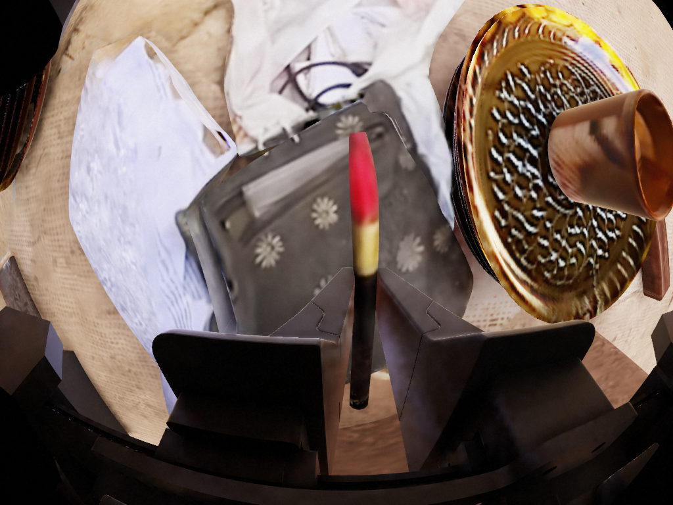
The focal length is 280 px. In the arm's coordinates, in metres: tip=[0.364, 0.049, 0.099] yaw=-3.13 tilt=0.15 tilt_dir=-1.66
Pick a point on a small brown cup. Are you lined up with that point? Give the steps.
Small brown cup: at (591, 150)
Spot straight below the gripper: (355, 252)
Offset right in the picture ~ 0.110 m
Offset up in the picture ~ 0.062 m
Picture right, in the arm's axes = (cos(yaw), sin(yaw)) = (cos(-3.13), sin(-3.13)) = (-1.000, -0.012)
Picture up, in the arm's axes = (-sin(yaw), cos(yaw)) = (0.012, -1.000)
Move = offset right * picture right + offset up * picture up = 0.110 * (-1.000, -0.012) + 0.062 * (0.012, -1.000) = (-0.109, -0.063) m
Target = tip + move = (0.364, 0.049) + (-0.109, -0.063) = (0.255, -0.014) m
Length of the move = sqrt((-0.109)**2 + (-0.063)**2) = 0.126 m
Lined up (within 0.02 m)? 0.126 >= 0.02, so no
